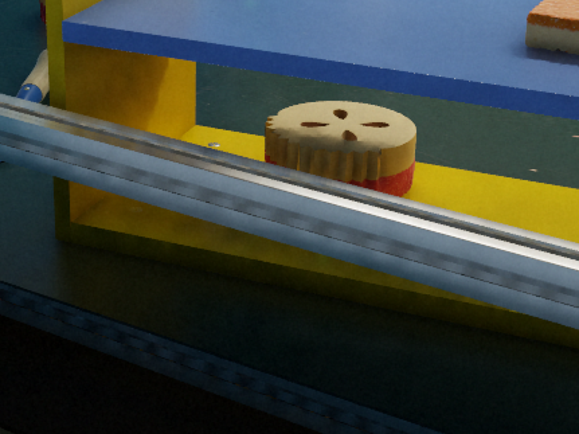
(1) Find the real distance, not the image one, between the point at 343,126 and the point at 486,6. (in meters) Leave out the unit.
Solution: 0.126
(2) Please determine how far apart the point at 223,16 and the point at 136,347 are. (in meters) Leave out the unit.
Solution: 0.204
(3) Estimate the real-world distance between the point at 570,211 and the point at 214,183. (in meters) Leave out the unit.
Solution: 0.283
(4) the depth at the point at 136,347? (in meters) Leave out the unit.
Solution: 0.793
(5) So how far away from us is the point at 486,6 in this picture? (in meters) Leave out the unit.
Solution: 0.844
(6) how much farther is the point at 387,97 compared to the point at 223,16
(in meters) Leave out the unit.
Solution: 0.323
